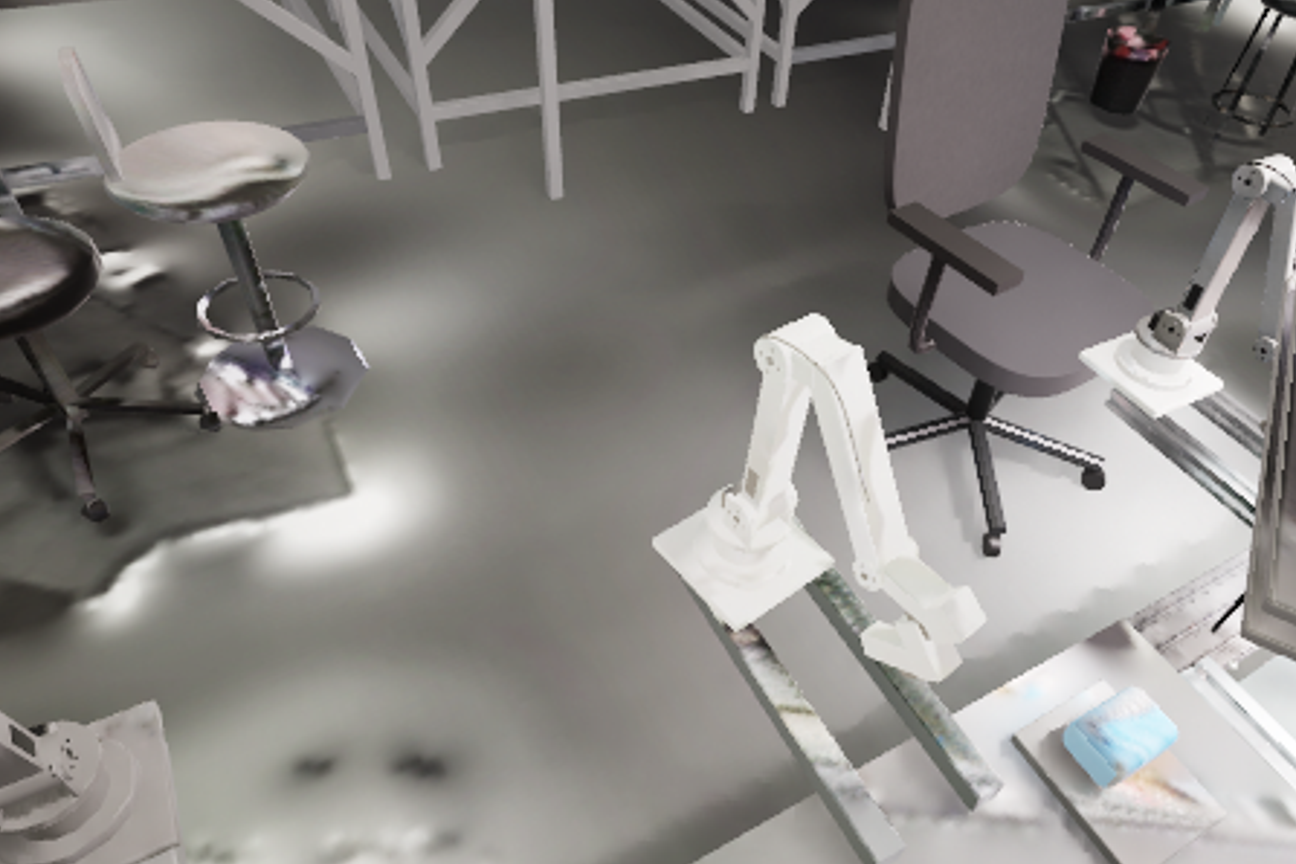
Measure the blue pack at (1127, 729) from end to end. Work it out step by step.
Real size ≈ 9.0 cm
Endpoints: (1081, 763), (1159, 707)
Apparent size = √((1159 - 1081)² + (763 - 707)²) = 96 px
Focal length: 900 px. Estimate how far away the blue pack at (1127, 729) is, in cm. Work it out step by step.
Depth = focal length · real size / apparent size = 900 · 9.0 / 96 = 84.4 cm
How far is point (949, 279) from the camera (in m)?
1.86
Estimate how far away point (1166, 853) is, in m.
0.76
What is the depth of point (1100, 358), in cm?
117.8
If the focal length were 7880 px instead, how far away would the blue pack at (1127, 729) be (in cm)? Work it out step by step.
Depth = focal length · real size / apparent size = 7880 · 9.0 / 96 = 738.8 cm
